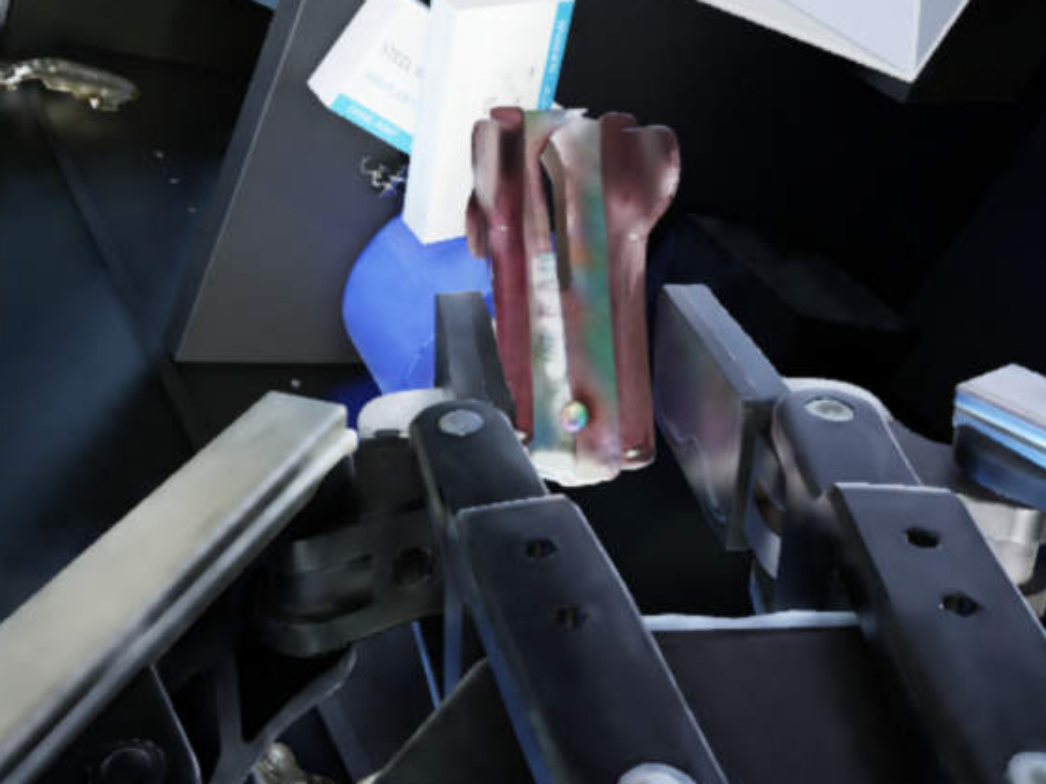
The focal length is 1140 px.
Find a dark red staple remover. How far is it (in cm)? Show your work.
Position in the image: (590, 319)
Edges: (551, 480), (578, 108)
Span in pixels = sqrt((578 - 551)^2 + (480 - 108)^2) = 373 px
Real span: about 5.8 cm
Distance = focal length * real span / span in pixels = 1140 * 5.8 / 373 = 17.7 cm
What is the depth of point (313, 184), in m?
0.510
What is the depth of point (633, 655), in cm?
8.4
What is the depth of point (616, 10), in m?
0.529
